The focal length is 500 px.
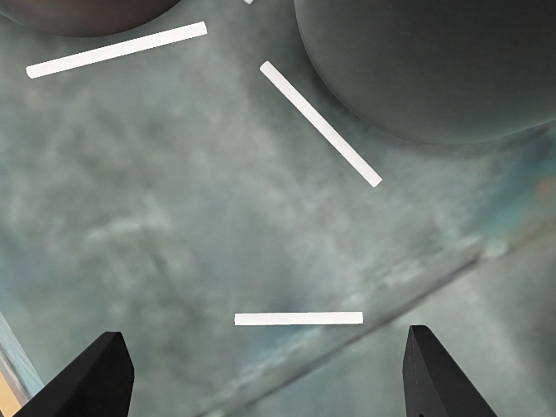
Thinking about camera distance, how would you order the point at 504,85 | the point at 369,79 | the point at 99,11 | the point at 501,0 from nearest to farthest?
the point at 501,0, the point at 504,85, the point at 369,79, the point at 99,11

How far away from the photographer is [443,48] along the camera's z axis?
0.227ft

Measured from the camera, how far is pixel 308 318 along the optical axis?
15.2cm

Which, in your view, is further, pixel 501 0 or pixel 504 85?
pixel 504 85

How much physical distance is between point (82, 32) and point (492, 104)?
0.12 m

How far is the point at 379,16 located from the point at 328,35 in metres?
0.03

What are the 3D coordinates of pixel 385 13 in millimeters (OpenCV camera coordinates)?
(16, -28, 71)

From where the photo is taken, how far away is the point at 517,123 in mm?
103

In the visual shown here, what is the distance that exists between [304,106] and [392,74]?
58 millimetres

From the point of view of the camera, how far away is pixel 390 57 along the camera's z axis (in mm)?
86

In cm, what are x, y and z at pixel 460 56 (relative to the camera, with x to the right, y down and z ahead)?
(2.6, -2.1, 6.9)

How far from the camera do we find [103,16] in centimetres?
14.4

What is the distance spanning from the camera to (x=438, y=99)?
0.09 m

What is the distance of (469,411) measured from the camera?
0.220 feet

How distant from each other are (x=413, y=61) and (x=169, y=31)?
0.315 ft

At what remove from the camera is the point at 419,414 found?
0.08m

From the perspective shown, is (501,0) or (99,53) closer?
(501,0)
